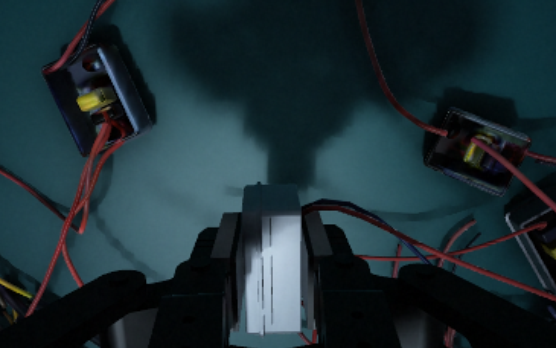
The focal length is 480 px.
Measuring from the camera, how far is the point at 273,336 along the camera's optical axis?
9.63 inches

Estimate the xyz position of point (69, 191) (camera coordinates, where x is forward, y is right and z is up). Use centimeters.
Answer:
(22.3, -9.7, -0.8)

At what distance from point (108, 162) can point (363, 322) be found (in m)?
0.168

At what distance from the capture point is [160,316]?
0.282 ft

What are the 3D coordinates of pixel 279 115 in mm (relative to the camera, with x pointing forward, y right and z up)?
(214, 1, 26)

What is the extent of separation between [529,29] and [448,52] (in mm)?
35

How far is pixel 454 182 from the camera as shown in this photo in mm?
224

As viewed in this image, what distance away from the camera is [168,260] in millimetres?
233

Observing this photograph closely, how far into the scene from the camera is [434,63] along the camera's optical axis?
209 millimetres

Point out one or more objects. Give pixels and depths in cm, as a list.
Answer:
- grey module [262, 264]: 14.6 cm
- open module [93, 67]: 19.5 cm

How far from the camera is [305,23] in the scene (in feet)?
0.670

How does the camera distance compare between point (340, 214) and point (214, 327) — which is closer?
point (214, 327)

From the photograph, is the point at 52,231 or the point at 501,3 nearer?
the point at 501,3

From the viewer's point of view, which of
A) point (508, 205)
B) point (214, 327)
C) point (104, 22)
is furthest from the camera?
point (508, 205)

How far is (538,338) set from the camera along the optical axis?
86 millimetres

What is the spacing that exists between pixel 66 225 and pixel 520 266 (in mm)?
212

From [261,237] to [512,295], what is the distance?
0.163 m

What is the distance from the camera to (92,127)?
8.18 inches
